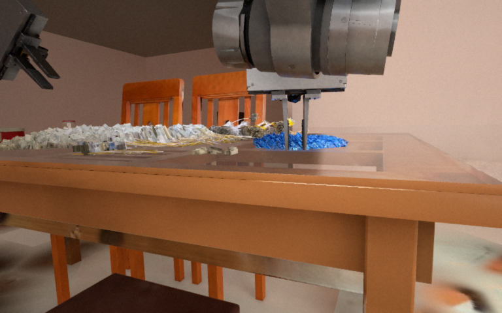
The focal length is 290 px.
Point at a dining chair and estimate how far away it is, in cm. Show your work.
Position in the image: (155, 96)
Edge pixels: (151, 121), (153, 80)
Span in the image = sqrt((153 - 151)**2 + (121 - 80)**2) = 41 px
Actual span ~ 22.4 cm
Depth = focal length * actual span / span in the image = 290 * 22.4 / 41 = 158.4 cm
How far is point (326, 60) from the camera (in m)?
0.230
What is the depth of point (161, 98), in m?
1.548
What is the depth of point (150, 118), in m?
1.589
